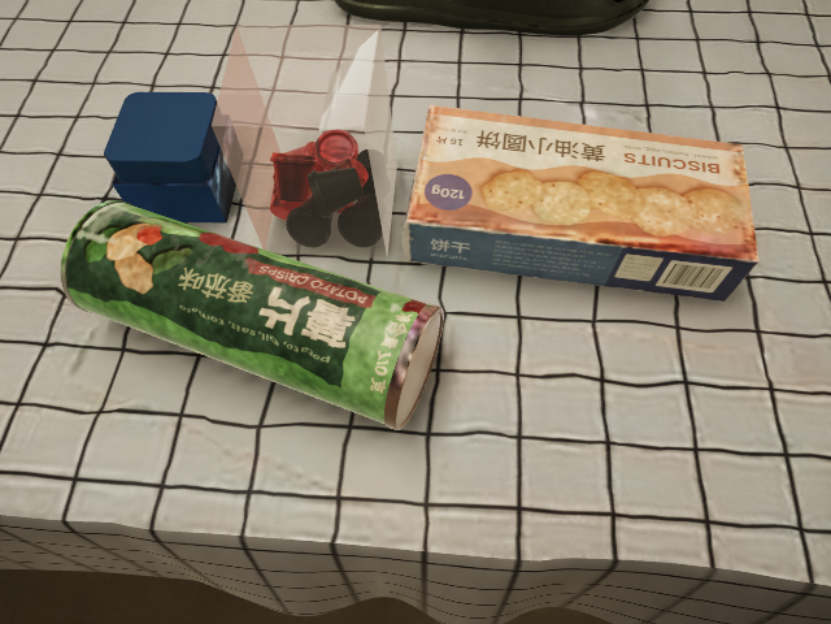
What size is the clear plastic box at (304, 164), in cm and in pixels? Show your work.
Real size ≈ 13.1 cm
Endpoints: (304, 25), (304, 254)
Size in pixels = 254 − 25 = 229 px
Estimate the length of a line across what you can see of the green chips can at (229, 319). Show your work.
Real size ≈ 6.3 cm
Endpoints: (215, 359), (255, 247)
Size in pixels = √((255 − 215)² + (359 − 247)²) = 119 px
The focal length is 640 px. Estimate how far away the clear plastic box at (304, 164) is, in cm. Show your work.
Depth = focal length × real size / size in pixels = 640 × 13.1 / 229 = 36.6 cm
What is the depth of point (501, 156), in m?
0.39
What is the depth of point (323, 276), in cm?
32.8
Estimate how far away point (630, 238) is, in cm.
35.5
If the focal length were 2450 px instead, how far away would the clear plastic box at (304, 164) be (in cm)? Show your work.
Depth = focal length × real size / size in pixels = 2450 × 13.1 / 229 = 140.2 cm
